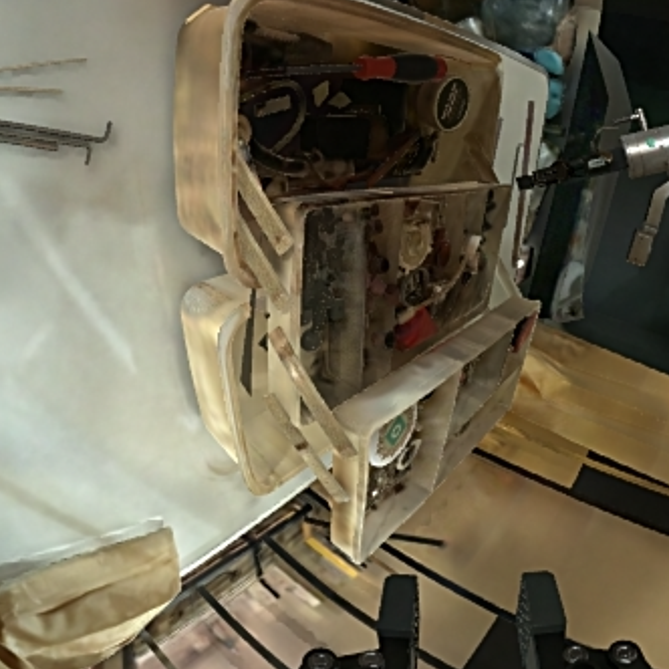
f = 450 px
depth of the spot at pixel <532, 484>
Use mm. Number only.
630
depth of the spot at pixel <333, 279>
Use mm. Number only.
311
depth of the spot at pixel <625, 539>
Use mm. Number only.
510
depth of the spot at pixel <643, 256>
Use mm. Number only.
437
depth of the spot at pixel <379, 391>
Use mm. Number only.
304
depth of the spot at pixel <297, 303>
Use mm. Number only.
264
